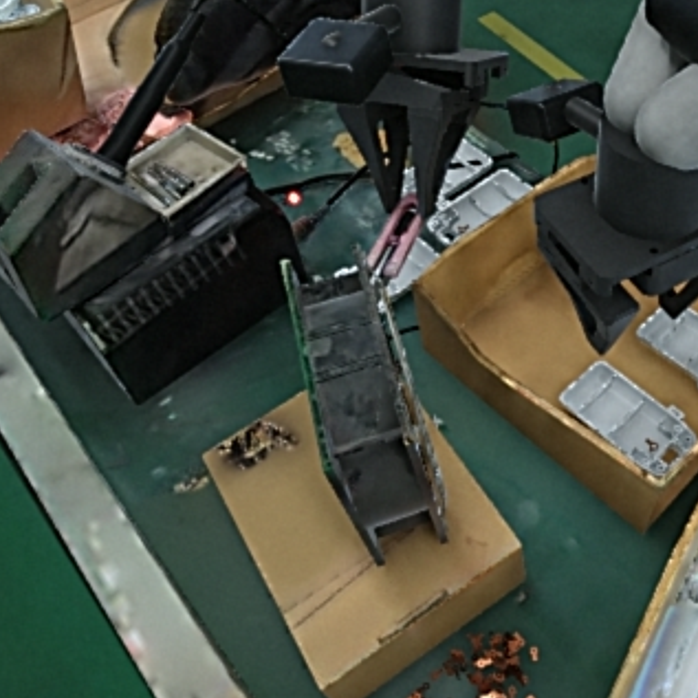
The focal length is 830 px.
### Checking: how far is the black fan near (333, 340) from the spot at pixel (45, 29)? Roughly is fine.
38 cm.

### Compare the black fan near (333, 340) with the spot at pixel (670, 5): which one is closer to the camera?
The spot at pixel (670, 5).

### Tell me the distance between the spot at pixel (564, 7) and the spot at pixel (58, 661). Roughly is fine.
199 cm.

